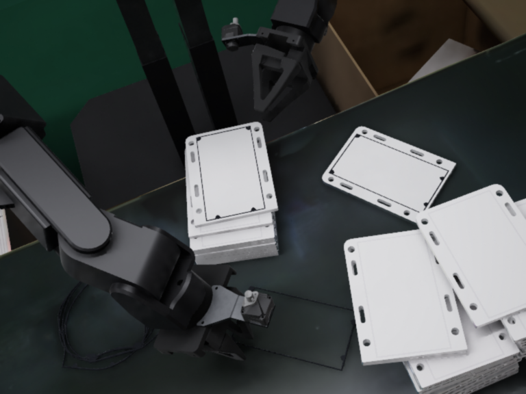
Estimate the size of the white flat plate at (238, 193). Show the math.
True span ≈ 10.5 cm
Endpoints: (189, 181), (269, 166)
Apparent span = sqrt((269 - 189)^2 + (181 - 166)^2) = 81 px
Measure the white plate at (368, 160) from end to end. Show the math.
True span ≈ 14.4 cm
Endpoints: (339, 151), (437, 195)
Apparent span = sqrt((437 - 339)^2 + (195 - 151)^2) = 107 px
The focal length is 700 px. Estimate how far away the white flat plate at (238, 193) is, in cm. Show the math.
Depth = focal length * true span / apparent span = 700 * 10.5 / 81 = 90.7 cm
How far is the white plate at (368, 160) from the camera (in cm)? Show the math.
Depth = focal length * true span / apparent span = 700 * 14.4 / 107 = 94.2 cm
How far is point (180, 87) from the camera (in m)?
1.761
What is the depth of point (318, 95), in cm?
167.6
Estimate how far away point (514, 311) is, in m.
0.700
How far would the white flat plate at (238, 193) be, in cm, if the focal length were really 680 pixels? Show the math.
Depth = focal length * true span / apparent span = 680 * 10.5 / 81 = 88.1 cm
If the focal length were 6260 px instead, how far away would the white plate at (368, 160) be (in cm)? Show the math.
Depth = focal length * true span / apparent span = 6260 * 14.4 / 107 = 842.5 cm
